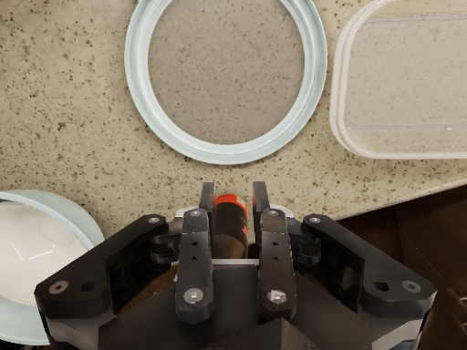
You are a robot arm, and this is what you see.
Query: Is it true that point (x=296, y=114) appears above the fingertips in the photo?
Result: Yes.
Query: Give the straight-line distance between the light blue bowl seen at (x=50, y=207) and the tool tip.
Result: Approx. 194 mm.
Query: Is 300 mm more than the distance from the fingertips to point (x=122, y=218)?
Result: Yes.
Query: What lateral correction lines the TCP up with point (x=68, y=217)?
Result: 156 mm left.
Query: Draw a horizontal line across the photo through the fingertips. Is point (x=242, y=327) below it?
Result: Yes.
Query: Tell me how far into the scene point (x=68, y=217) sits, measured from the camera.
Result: Approx. 293 mm.
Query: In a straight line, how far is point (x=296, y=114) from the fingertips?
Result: Approx. 150 mm.
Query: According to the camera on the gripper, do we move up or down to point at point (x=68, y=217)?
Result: Down.
